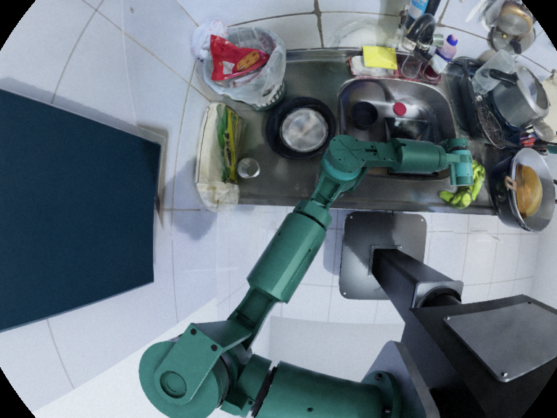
> Say the depth of the red snack wrapper seen at x=243, y=57. Answer in inches.
As far as I can tell, the red snack wrapper seen at x=243, y=57 is 21.9 inches from the camera.
> Along the viewing direction, how far away is the pressure cooker seen at x=510, y=116 (inches)?
The pressure cooker seen at x=510, y=116 is at a depth of 15.3 inches.
> How much is the distance from the black faucet spout seen at x=426, y=19 to the pressure cooker seen at x=510, y=116 (inches)?
A straight line from the black faucet spout seen at x=426, y=19 to the pressure cooker seen at x=510, y=116 would be 21.9 inches long.
